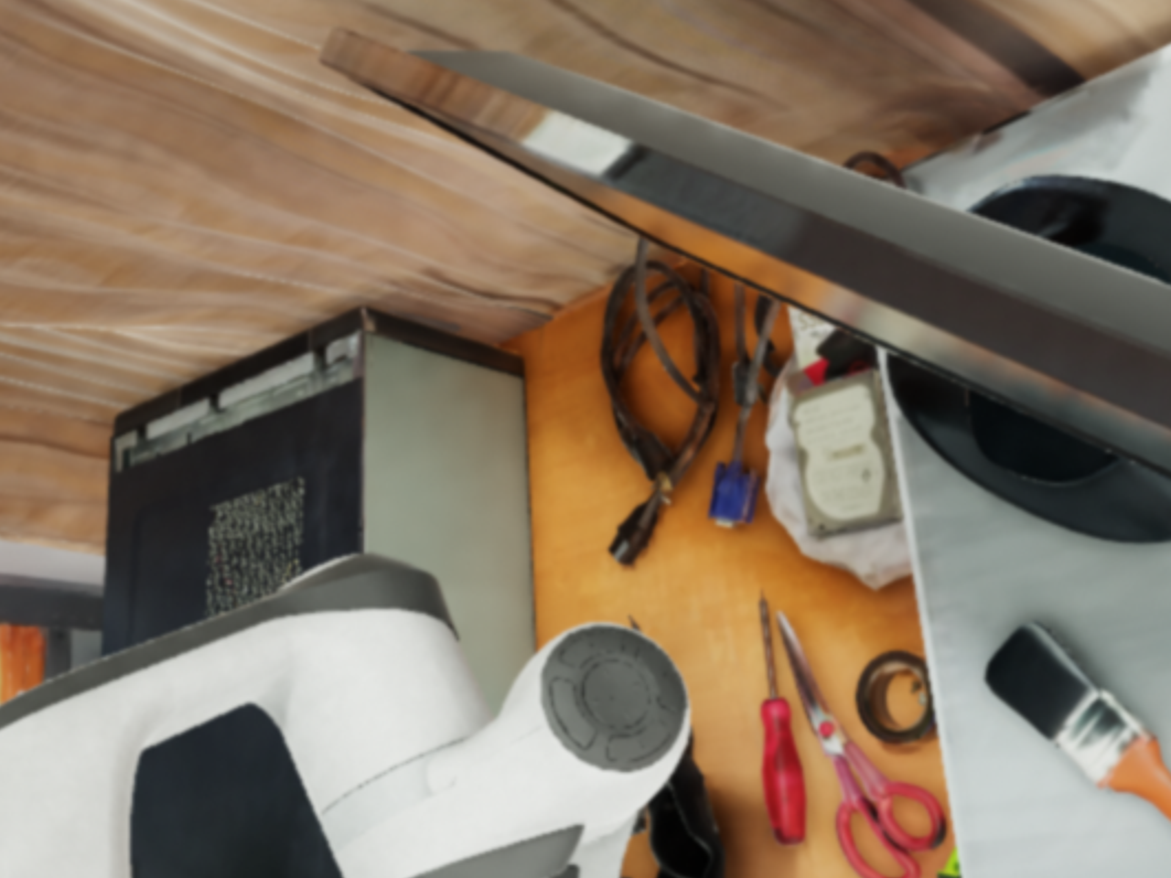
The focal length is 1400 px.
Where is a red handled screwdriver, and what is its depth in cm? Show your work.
Location: (777, 759)
Edges: (760, 598), (791, 844)
Size in the image = √((791 - 760)² + (844 - 598)²) = 248 px
Real size ≈ 17.2 cm
Depth = focal length × real size / size in the image = 1400 × 17.2 / 248 = 97.1 cm
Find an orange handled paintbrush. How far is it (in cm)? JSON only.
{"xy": [1059, 700], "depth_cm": 72.2}
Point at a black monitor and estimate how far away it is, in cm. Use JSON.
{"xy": [1130, 395], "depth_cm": 36.8}
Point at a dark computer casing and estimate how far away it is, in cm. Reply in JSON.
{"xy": [195, 475], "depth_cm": 120.3}
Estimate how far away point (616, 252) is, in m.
1.079
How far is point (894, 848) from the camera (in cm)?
88.7
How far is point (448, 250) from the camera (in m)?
1.034
